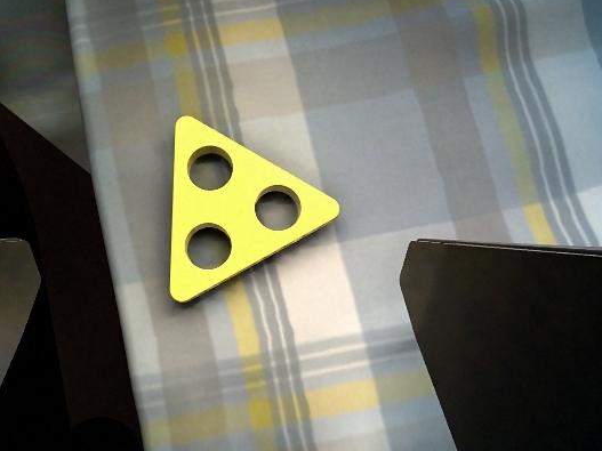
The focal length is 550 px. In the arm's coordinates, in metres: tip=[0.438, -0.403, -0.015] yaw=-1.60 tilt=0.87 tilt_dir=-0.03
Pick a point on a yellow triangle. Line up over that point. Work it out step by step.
Yellow triangle: at (231, 201)
Going straight down, the gripper lands at: (224, 270)
Offset right in the picture: about 0.002 m
Offset up in the picture: about 0.018 m
Picture right, in the arm's axes = (cos(yaw), sin(yaw)) = (cos(-1.60), sin(-1.60)) = (-0.029, -1.000)
Picture up, in the arm's axes = (-sin(yaw), cos(yaw)) = (1.000, -0.029)
Move = offset right * picture right + offset up * picture up = 0.002 * (-0.029, -1.000) + 0.018 * (1.000, -0.029) = (0.018, -0.003) m
New position = tip + move = (0.438, -0.403) + (0.018, -0.003) = (0.456, -0.406) m
Length of the move = sqrt(0.018^2 + (-0.003)^2) = 0.018 m
Lined up already (within 0.02 m)? 0.018 < 0.02, so yes
